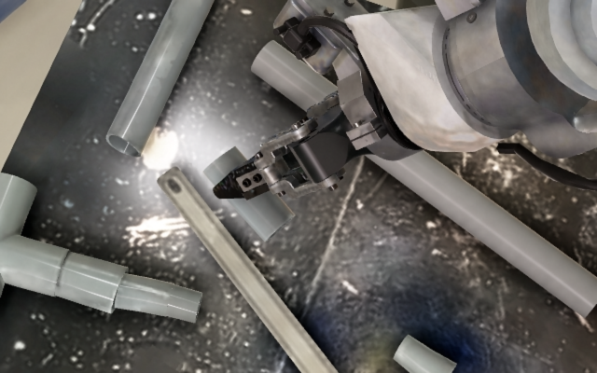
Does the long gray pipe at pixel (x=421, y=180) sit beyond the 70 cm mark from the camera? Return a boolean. True
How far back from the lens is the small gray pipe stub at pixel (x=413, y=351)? Maybe 87.0 cm.
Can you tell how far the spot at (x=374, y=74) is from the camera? 69.7 cm from the camera.
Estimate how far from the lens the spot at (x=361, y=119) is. Close to 72.4 cm.
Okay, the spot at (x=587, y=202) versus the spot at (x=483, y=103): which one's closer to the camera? the spot at (x=483, y=103)
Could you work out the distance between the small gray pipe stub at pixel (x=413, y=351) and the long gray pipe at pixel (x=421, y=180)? Around 11.7 cm.
